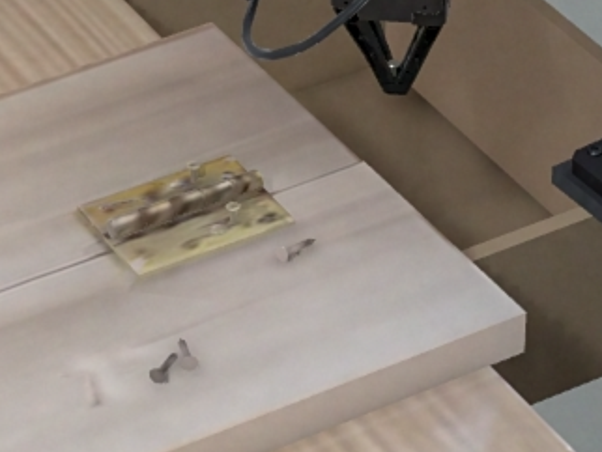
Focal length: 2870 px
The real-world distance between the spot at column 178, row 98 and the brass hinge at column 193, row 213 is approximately 0.12m.
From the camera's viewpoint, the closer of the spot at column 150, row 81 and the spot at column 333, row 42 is the spot at column 150, row 81.
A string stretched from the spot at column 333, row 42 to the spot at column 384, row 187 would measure 0.44m.
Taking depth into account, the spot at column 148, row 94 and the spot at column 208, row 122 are 0.05m apart.
